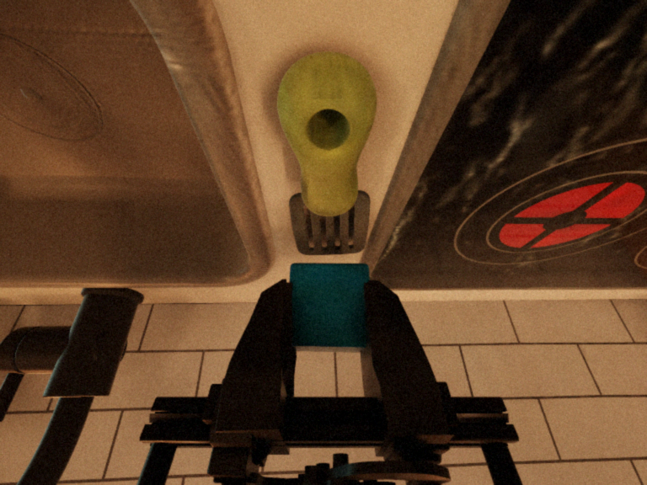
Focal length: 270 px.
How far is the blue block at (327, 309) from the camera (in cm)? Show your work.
Real size ≈ 3.3 cm
Endpoints: (327, 351), (329, 262)
Size in pixels = √((329 − 327)² + (351 − 262)²) = 89 px
Distance from the camera = focal length × real size / size in pixels = 270 × 3.3 / 89 = 10.0 cm
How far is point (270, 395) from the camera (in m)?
0.069
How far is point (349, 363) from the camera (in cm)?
20.8
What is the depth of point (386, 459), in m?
0.079
